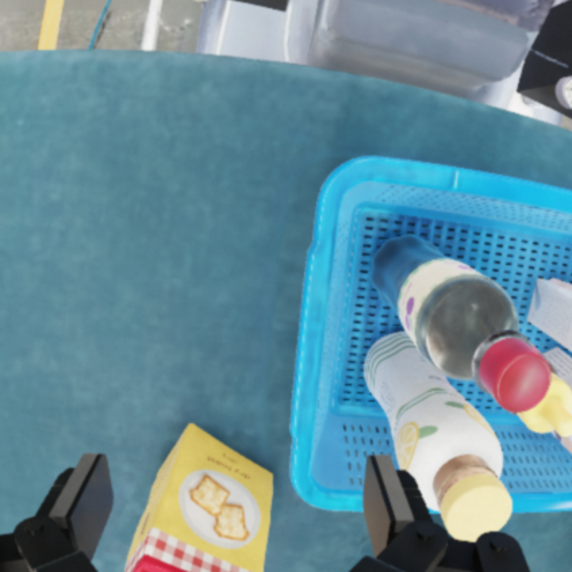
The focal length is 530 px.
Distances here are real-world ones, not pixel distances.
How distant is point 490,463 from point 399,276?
0.449 feet

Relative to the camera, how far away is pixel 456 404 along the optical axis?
1.050 feet

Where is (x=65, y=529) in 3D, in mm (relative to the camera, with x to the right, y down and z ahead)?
(-60, 64, 123)

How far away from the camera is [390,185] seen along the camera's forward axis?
34.9cm

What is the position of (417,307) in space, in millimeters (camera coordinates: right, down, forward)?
(75, 11, 299)

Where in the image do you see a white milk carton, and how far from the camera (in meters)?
[567, 314], 0.396 meters

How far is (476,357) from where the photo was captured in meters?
0.240

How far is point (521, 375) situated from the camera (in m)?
0.216

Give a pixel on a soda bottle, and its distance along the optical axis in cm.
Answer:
[444,302], 27.7 cm

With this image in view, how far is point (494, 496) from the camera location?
0.255 meters

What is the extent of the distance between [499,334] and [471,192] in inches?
5.21

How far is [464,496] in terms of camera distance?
0.835 feet

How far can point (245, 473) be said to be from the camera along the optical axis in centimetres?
47.0

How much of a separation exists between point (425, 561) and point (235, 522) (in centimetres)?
34.3

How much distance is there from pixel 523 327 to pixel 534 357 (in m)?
0.277

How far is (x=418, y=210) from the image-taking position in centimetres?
43.7
